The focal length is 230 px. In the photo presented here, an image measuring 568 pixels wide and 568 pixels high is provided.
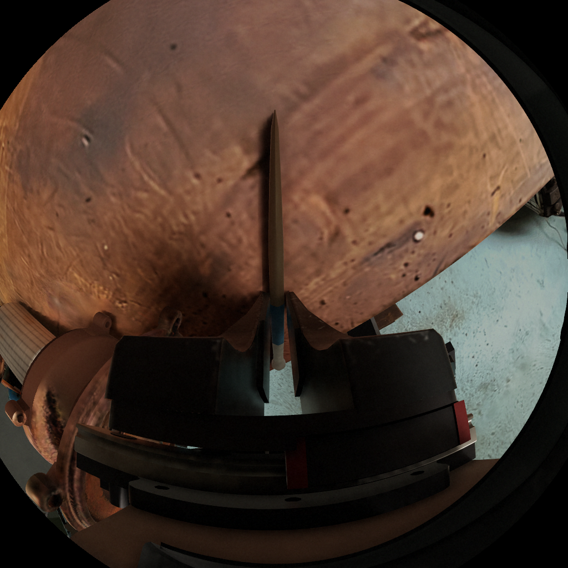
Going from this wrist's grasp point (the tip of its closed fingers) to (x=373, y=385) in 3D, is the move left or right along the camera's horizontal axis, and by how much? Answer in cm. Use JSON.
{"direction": "right", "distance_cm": 1.7}

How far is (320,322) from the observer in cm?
9.1

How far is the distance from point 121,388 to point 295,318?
3.07 inches

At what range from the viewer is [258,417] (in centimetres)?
2.7

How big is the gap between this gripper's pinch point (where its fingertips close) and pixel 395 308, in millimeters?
628

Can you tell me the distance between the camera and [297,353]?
84 mm

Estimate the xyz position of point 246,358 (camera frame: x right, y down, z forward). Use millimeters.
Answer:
(-10, 20, 58)

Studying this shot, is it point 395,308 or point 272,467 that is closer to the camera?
point 272,467

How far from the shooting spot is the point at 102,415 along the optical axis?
6.6 cm

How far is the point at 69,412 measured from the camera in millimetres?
82

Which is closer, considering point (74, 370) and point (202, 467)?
point (202, 467)

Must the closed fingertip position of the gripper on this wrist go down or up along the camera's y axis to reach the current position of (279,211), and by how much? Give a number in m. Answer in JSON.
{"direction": "up", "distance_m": 0.038}

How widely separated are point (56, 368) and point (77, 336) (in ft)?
0.10

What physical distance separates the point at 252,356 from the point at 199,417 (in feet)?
0.14

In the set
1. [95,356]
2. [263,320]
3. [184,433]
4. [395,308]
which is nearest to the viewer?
[184,433]

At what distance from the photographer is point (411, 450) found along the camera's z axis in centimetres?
2.4

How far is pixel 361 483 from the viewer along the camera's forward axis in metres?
0.03

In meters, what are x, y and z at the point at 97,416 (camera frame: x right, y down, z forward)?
(-0.081, 0.058, 0.064)

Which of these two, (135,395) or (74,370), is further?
(74,370)

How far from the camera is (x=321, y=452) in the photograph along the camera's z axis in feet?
0.08

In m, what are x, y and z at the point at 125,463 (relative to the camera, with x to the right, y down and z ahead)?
(-0.028, 0.031, 0.024)

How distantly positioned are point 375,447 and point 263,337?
67mm

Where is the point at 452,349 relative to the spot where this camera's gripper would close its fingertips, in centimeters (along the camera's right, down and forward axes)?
(19.3, 6.9, 5.9)

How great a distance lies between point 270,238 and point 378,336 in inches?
3.41

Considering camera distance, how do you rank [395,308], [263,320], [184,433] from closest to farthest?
[184,433] → [263,320] → [395,308]

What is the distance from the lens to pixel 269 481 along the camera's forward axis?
0.085ft
